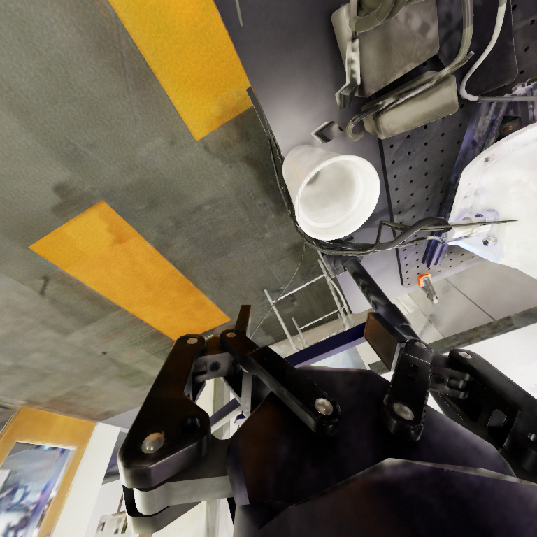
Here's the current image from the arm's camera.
<question>The dark cord at (354, 120) sits on which side of the fingers, left or right? Use a full sentence.</question>
<answer>Relative to my fingers, the dark cord at (354, 120) is on my right.</answer>
<question>How much must you move, and which ways, to put your fingers on the surface at (519, 110)? Use a full sentence.</question>
<answer>The end effector reaches the surface at (519, 110) with its fingertips after moving 31.5 centimeters to the right, 21.4 centimeters up and 18.2 centimeters forward.</answer>
<question>Is the cup at (323, 214) right of the gripper or left of it? Use a full sentence.</question>
<answer>To bring the tool in line with the cup at (323, 214), nudge it right.</answer>
<question>What vertical correction in the tool frame aligns the tool tip with the cup at (323, 214)? Use a full sentence.</question>
<answer>In the wrist camera image, the vertical offset of the cup at (323, 214) from the gripper's pointing line is 7.6 centimeters up.</answer>
